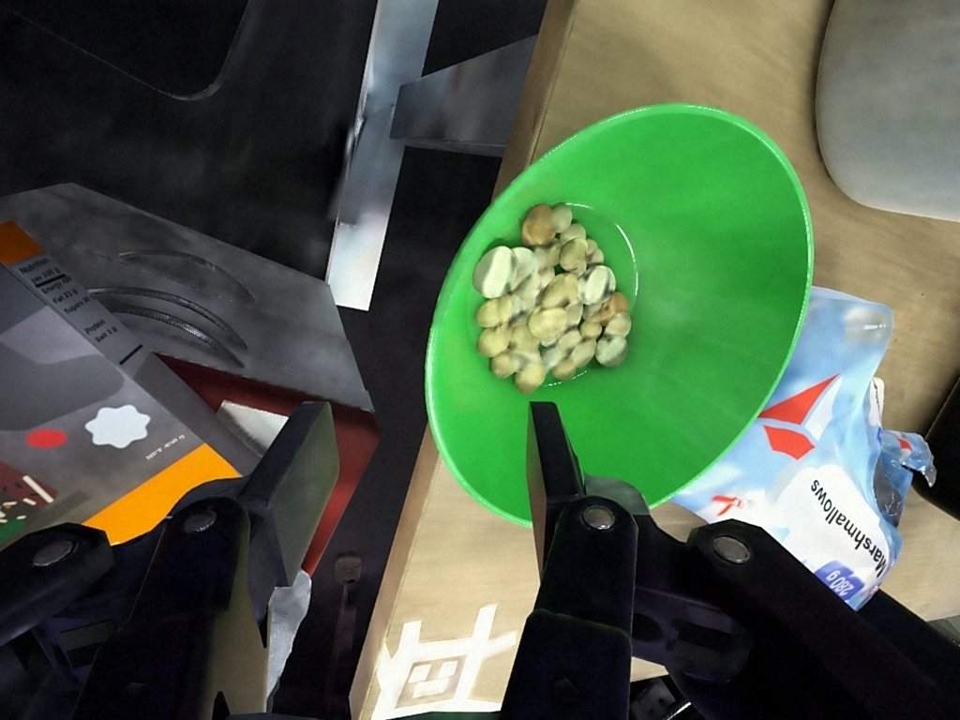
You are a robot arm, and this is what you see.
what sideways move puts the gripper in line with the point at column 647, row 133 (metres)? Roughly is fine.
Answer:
Probably 0.07 metres to the right.
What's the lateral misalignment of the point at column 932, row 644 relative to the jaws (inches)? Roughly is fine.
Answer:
Around 11 inches to the right.
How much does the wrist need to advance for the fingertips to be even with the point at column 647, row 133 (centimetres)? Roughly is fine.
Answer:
About 7 centimetres, forward only.
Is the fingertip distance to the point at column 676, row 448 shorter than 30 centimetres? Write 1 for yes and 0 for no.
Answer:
1
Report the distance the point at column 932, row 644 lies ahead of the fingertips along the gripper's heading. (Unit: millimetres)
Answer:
That'd be 82 millimetres.
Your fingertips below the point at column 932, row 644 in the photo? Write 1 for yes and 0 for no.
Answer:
0.
